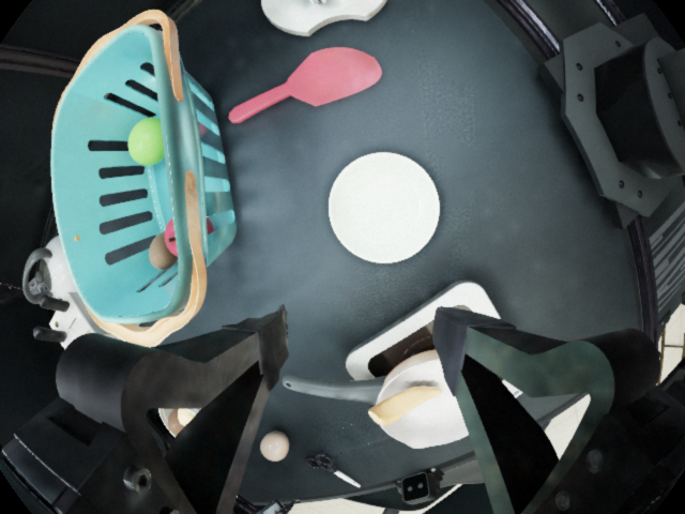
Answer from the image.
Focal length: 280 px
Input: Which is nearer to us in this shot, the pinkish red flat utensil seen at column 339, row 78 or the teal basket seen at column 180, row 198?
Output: The teal basket.
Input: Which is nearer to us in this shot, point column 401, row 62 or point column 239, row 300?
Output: Point column 401, row 62.
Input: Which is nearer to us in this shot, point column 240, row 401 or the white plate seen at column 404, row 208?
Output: Point column 240, row 401.
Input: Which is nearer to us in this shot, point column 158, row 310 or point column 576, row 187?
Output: Point column 158, row 310.
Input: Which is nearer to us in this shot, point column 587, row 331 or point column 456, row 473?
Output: Point column 587, row 331.
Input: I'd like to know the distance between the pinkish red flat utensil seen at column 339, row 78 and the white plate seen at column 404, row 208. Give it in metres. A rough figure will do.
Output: Approximately 0.14 m.
